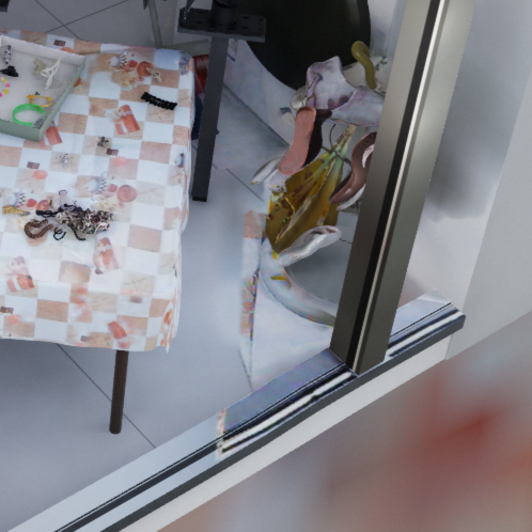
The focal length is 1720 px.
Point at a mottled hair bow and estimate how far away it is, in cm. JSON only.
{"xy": [83, 219], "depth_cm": 357.9}
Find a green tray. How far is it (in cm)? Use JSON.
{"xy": [67, 71], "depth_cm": 397.5}
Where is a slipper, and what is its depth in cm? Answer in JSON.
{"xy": [298, 156], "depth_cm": 394.8}
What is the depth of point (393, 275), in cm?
367.9
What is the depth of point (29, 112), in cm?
385.4
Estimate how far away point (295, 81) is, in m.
4.451
